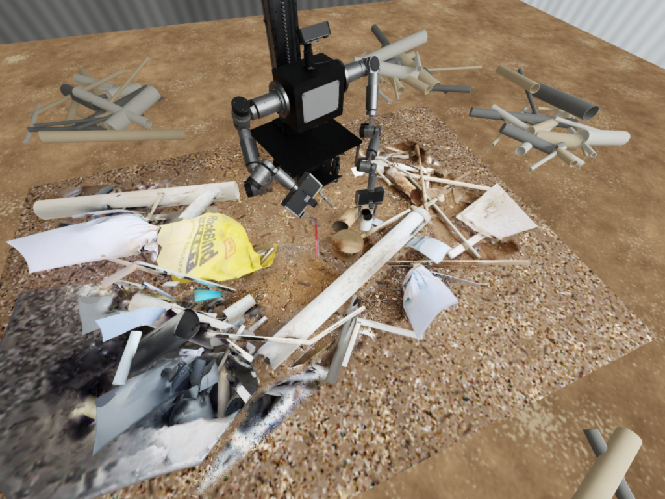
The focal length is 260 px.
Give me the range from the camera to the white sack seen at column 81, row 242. approx. 132 centimeters
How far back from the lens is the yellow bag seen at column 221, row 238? approx. 133 centimeters
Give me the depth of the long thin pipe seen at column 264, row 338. approx. 112 centimeters
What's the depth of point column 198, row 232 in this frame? approx. 132 centimeters
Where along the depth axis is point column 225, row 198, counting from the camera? approx. 166 centimeters
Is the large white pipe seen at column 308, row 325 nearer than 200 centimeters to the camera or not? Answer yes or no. yes
